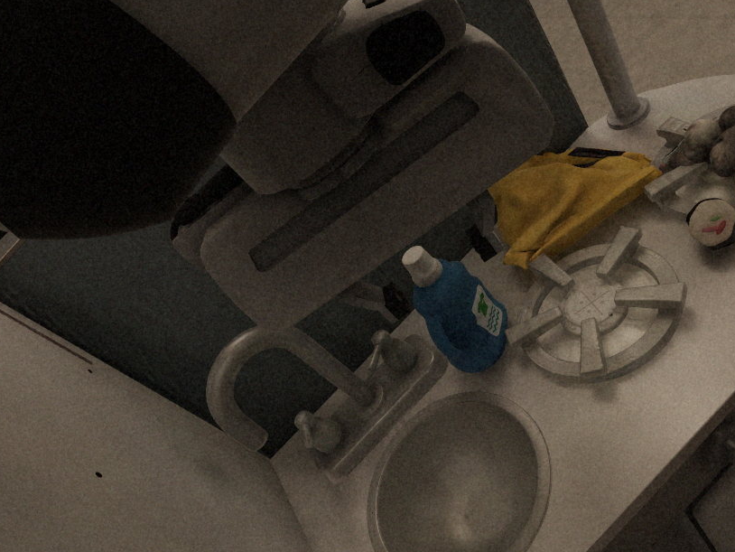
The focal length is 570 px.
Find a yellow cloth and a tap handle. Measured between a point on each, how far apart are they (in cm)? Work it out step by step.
Yellow cloth: at (545, 197), depth ≈ 50.2 cm
Tap handle: at (330, 431), depth ≈ 50.0 cm
Offset across the image ≈ 28.2 cm
Depth offset = 50.2 - 50.0 = 0.2 cm
Straight-line distance = √(offset across the image² + depth offset²) = √(28.2² + 0.2²) = 28.2 cm
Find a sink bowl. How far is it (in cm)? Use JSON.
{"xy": [469, 533], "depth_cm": 47.0}
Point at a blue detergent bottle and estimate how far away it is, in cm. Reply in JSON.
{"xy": [454, 320], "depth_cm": 43.7}
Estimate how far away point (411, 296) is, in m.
0.58
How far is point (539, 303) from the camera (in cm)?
48.9
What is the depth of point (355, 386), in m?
0.49
